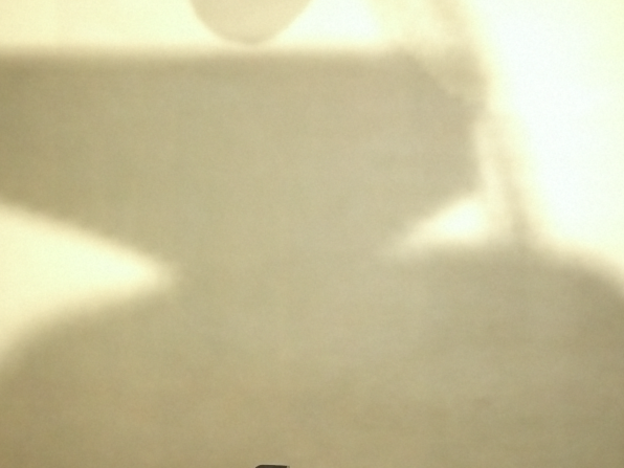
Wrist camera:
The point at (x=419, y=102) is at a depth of 24 cm.
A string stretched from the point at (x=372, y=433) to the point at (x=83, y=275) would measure 11 cm.
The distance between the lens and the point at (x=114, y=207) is 25 cm.
